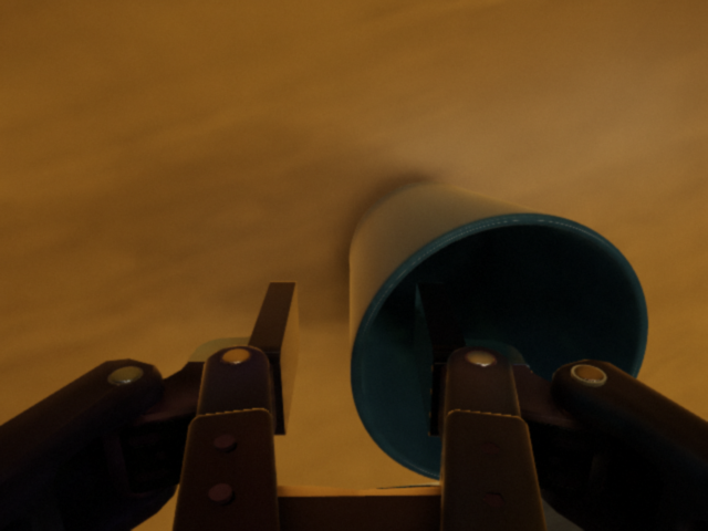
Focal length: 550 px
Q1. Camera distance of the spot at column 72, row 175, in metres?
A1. Approximately 0.188 m.

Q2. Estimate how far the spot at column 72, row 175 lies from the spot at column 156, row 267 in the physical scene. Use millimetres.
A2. 42 mm

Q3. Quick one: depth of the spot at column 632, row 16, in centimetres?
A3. 19.5 cm.

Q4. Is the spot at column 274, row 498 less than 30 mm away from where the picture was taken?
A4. No

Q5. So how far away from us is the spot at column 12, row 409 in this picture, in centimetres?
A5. The spot at column 12, row 409 sits about 21.6 cm away.

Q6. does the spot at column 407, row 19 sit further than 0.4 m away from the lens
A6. No

